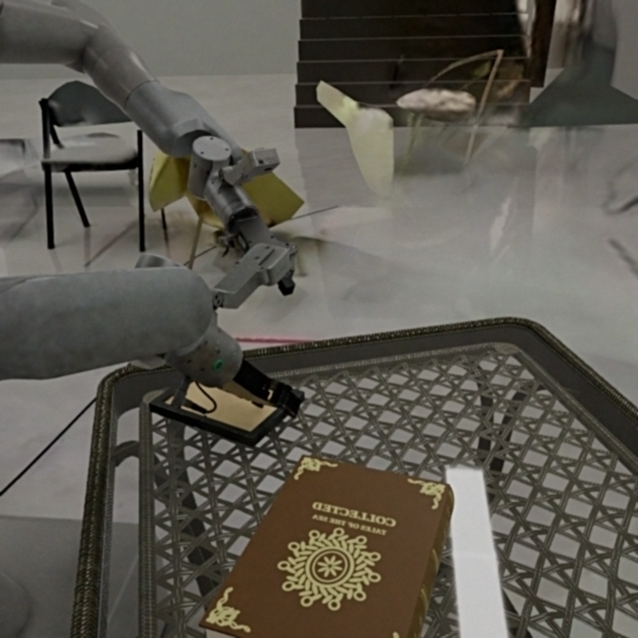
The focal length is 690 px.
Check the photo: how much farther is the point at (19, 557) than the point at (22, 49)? 16.8 cm.
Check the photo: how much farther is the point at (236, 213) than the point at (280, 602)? 47.6 cm.
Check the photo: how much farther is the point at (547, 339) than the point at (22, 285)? 52.8 cm.
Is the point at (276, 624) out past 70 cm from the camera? No.
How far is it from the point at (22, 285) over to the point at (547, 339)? 74.9 cm.
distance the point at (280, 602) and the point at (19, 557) 79.9 cm.
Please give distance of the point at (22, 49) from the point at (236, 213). 37.7 cm.
